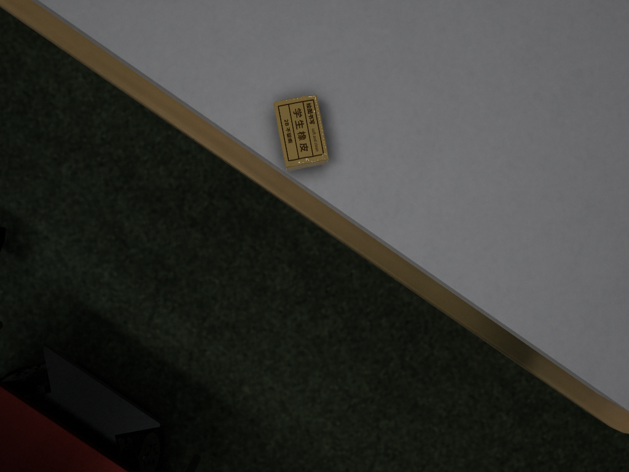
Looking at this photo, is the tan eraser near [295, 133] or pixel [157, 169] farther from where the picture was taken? That's pixel [157, 169].
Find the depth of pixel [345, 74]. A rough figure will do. Estimated at 17 cm.
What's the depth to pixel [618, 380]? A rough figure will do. About 17 cm from the camera.
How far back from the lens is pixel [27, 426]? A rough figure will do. Looks like 56 cm.
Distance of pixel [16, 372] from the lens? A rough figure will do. I'd estimate 76 cm.
